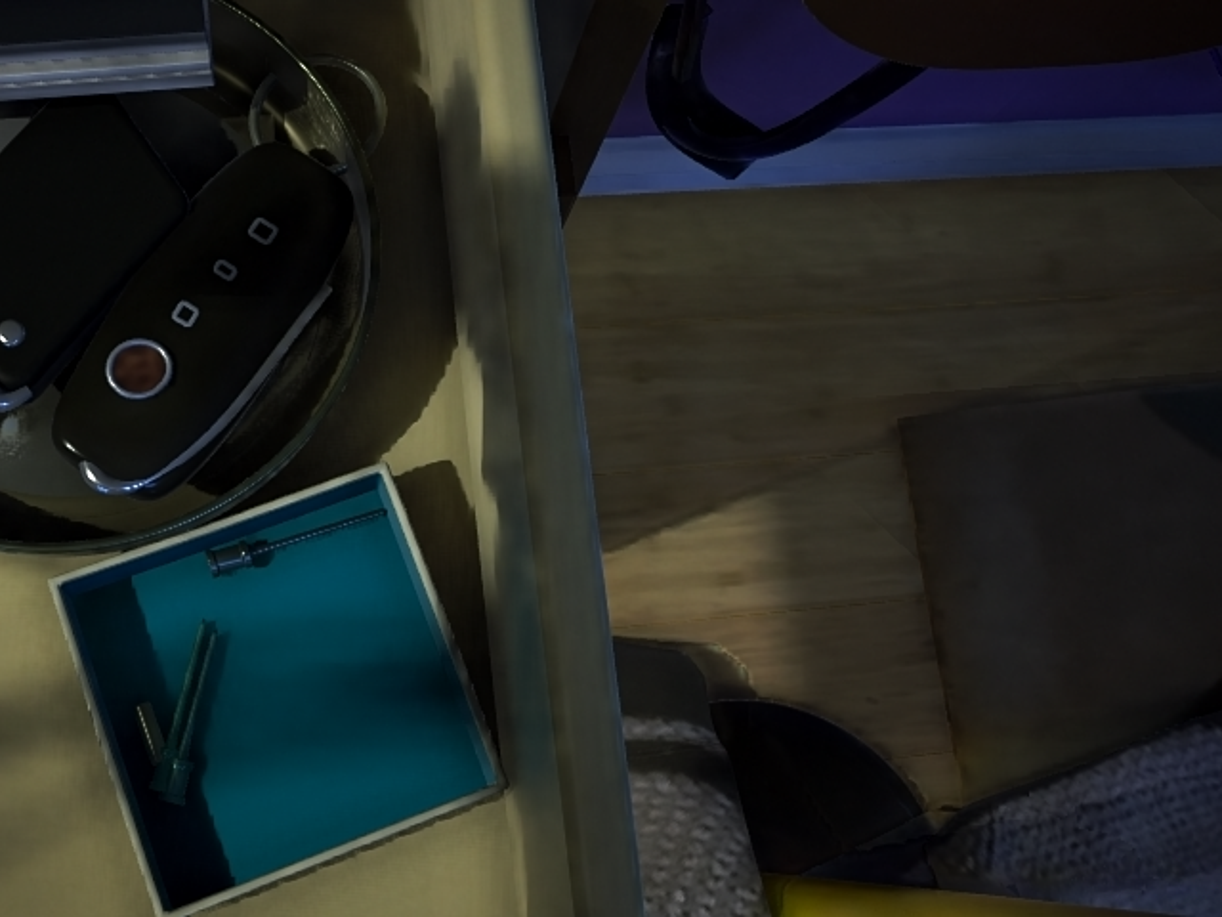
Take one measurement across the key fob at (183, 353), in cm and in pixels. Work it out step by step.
Physical size: about 8.6 cm
Edges: (94, 488), (314, 159)
Size in pixels = sqrt((314 - 94)^2 + (488 - 159)^2) = 396 px
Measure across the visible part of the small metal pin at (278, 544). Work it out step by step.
Physical size: about 3.8 cm
Edges: (208, 565), (383, 513)
Size in pixels = sqrt((383 - 208)^2 + (565 - 513)^2) = 183 px
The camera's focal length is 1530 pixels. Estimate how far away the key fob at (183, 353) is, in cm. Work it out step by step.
Depth = focal length * physical size / size in pixels = 1530 * 8.6 / 396 = 33.2 cm
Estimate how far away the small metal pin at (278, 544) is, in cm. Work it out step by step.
Depth = focal length * physical size / size in pixels = 1530 * 3.8 / 183 = 31.8 cm
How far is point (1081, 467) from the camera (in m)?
1.426
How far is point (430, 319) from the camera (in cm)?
34.2
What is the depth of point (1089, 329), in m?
1.470
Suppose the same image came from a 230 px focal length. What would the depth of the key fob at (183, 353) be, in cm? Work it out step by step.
Depth = focal length * physical size / size in pixels = 230 * 8.6 / 396 = 5.0 cm
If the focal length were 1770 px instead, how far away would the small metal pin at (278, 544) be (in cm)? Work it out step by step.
Depth = focal length * physical size / size in pixels = 1770 * 3.8 / 183 = 36.8 cm
